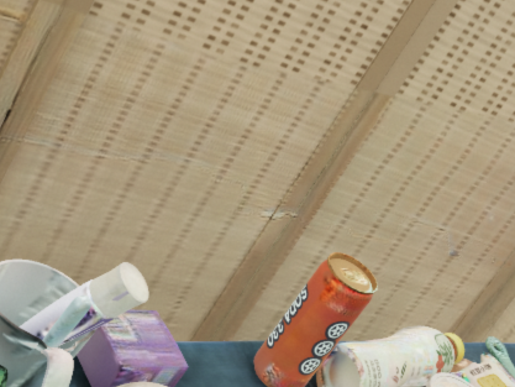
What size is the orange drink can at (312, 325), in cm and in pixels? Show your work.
True size ~ 15.0 cm
Opposite edges: (268, 386), (360, 262)
Apparent size = sqrt((360 - 268)**2 + (386 - 262)**2) = 154 px
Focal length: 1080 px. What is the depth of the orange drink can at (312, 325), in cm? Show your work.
Distance from the camera = focal length * true size / apparent size = 1080 * 15.0 / 154 = 105.2 cm
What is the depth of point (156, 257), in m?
1.745
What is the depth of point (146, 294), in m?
0.790
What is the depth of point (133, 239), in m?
1.698
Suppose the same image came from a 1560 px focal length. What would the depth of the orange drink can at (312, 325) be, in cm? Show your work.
Distance from the camera = focal length * true size / apparent size = 1560 * 15.0 / 154 = 151.9 cm
